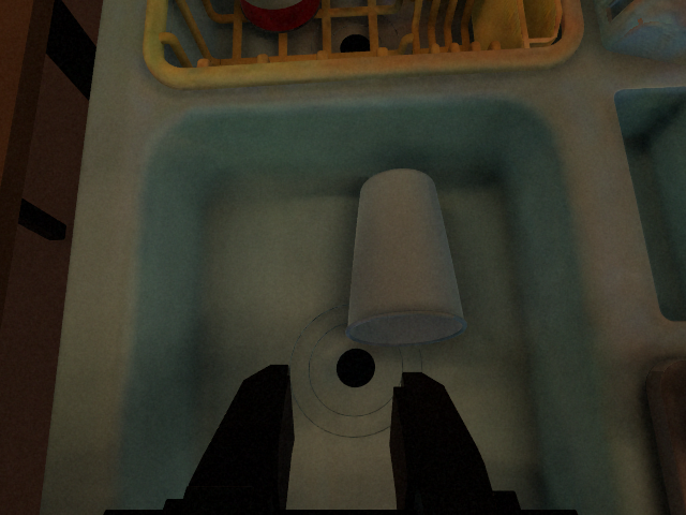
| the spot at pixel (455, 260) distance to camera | 9.7 inches |
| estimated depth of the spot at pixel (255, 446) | 4.4 inches |
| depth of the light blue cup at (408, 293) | 7.6 inches |
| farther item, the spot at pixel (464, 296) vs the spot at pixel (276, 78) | the spot at pixel (464, 296) |
